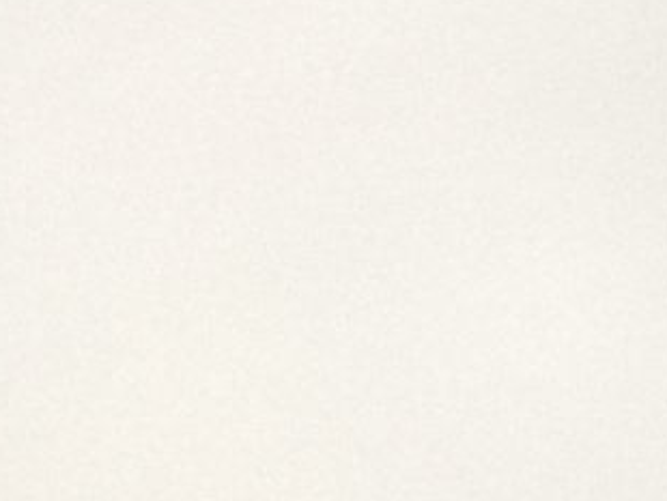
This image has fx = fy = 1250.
From where the picture was taken, the point at x=511, y=332 is about 415 millimetres away.
The estimated distance from the point at x=44, y=74 to the point at x=153, y=194 is 108 millimetres.
Seen from the camera, the point at x=597, y=104 lies at a depth of 526 millimetres.
